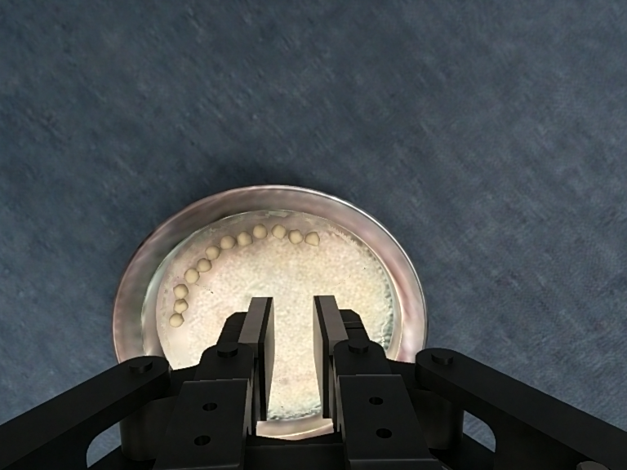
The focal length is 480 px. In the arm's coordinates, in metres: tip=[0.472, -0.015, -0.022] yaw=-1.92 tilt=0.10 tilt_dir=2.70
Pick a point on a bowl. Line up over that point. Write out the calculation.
Bowl: at (130, 336)
Going straight down, the gripper lands at: (294, 257)
Error right in the picture ≈ -0.072 m
Error up in the picture ≈ -0.028 m
Picture right, in the arm's axes = (cos(yaw), sin(yaw)) = (cos(-1.92), sin(-1.92)) = (-0.342, -0.940)
Picture up, in the arm's axes = (-sin(yaw), cos(yaw)) = (0.940, -0.342)
Move = error right × picture right + error up × picture up = -0.072 × (-0.342, -0.940) + (-0.028) × (0.940, -0.342) = (-0.002, 0.077) m
Goal = tip + move = (0.472, -0.015) + (-0.002, 0.077) = (0.470, 0.062) m
Length of the move = √((-0.002)² + 0.077²) = 0.077 m
Lined up before moving (within 0.02 m)? 0.077 ≥ 0.02, so no
